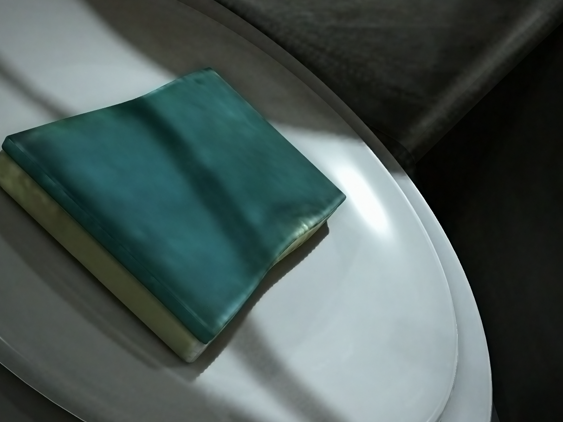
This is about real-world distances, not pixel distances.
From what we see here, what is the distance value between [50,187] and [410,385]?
0.125 meters

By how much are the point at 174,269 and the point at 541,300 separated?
16.6 centimetres

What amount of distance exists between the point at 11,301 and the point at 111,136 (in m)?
0.067

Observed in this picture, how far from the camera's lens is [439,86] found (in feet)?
1.268

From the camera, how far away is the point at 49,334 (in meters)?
0.160

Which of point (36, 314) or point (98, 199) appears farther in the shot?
point (98, 199)

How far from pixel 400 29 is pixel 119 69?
0.519ft

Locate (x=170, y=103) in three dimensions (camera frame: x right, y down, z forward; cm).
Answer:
(-3.8, -3.7, 24.4)

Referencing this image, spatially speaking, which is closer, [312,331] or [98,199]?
[98,199]

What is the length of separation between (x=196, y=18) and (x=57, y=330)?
184 millimetres

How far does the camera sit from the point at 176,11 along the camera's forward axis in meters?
0.303

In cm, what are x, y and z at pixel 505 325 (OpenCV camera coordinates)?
(9.3, 4.7, 29.6)

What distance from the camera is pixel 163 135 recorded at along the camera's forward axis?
0.228m

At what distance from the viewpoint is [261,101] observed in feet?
1.016

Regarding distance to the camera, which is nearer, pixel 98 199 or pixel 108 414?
pixel 108 414

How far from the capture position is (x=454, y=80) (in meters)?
0.384

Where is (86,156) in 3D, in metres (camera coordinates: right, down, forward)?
(-0.054, -0.015, 0.198)

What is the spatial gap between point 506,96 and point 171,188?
0.701 ft

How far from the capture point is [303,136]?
0.310 m

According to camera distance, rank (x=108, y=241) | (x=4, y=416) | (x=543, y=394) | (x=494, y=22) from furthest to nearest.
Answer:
(x=494, y=22), (x=543, y=394), (x=108, y=241), (x=4, y=416)

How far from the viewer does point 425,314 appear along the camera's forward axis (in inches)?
10.23

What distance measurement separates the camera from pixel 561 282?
0.281 metres

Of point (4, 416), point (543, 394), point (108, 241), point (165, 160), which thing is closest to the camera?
point (4, 416)
